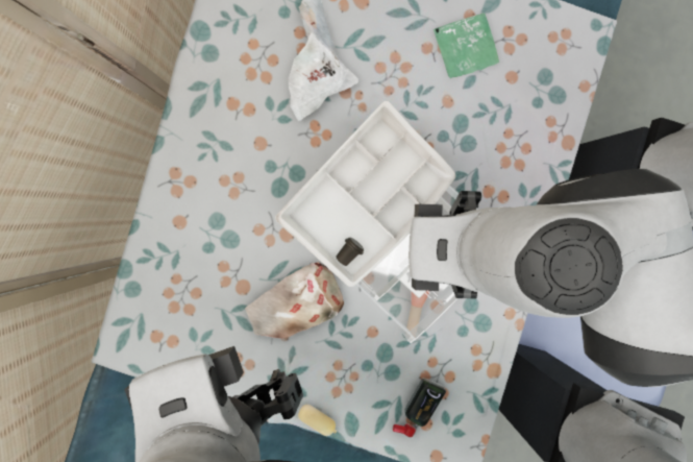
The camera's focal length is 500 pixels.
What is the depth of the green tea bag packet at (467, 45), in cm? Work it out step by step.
True size ~ 9.6 cm
Endpoints: (441, 54), (492, 37)
Size in pixels = sqrt((492 - 441)**2 + (54 - 37)**2) = 54 px
Distance from the camera = focal length * true size / size in pixels = 500 * 9.6 / 54 = 88.9 cm
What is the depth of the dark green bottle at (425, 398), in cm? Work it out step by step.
True size ~ 7.7 cm
Endpoints: (412, 421), (435, 382)
Size in pixels = sqrt((435 - 412)**2 + (421 - 382)**2) = 45 px
Distance from the camera = focal length * true size / size in pixels = 500 * 7.7 / 45 = 85.6 cm
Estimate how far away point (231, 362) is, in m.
0.415
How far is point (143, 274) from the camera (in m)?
0.862
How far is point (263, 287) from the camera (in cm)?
87.4
